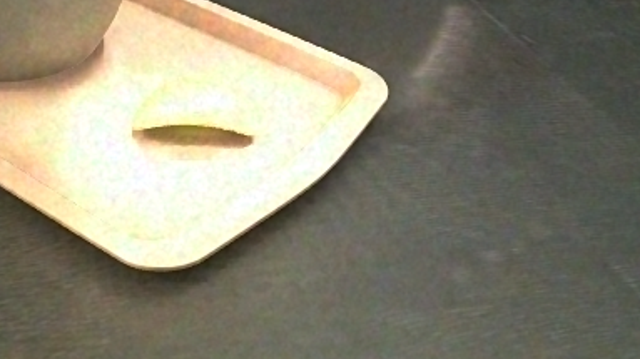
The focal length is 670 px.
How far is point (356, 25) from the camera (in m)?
0.35
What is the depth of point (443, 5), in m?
0.38
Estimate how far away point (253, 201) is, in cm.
22.6
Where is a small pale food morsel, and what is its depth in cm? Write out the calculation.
Position in the image: (218, 109)
Opposite edges: (143, 100), (250, 106)
Apparent size = √((250 − 143)² + (106 − 100)²) = 107 px
True size ≈ 4.3 cm
Distance from the camera = focal length × true size ÷ apparent size = 670 × 4.3 ÷ 107 = 26.9 cm
